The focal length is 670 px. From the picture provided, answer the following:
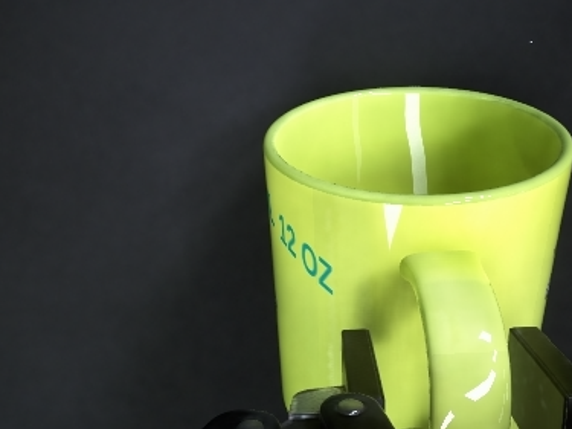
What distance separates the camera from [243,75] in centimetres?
22.9

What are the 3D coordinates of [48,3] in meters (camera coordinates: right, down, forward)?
(-0.076, -0.067, 0.217)

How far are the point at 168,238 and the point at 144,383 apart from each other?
0.07m

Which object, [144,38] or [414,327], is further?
[144,38]

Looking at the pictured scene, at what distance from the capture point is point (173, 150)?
0.24 m

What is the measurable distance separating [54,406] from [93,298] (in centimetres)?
6.3

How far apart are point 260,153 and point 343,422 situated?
0.14m

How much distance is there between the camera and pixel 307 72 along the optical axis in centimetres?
22.9

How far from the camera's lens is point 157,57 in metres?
0.23

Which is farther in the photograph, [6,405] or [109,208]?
[6,405]

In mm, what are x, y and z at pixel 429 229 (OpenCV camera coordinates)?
(34, 4, 159)

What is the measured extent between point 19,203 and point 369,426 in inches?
7.10

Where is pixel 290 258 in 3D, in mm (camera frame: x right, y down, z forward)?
(1, 12, 187)

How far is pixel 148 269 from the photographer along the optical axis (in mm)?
263

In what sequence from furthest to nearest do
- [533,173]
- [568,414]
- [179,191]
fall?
[179,191] > [533,173] > [568,414]

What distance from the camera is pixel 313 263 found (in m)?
0.18

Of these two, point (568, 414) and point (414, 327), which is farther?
point (414, 327)

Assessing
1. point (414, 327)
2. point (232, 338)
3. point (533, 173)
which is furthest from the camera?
point (232, 338)

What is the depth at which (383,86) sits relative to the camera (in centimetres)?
23.1

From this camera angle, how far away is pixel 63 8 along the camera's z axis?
0.715 ft

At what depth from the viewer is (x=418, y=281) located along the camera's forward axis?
153 millimetres

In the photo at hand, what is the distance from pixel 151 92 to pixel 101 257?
0.07 metres

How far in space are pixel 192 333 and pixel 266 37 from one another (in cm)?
12.5
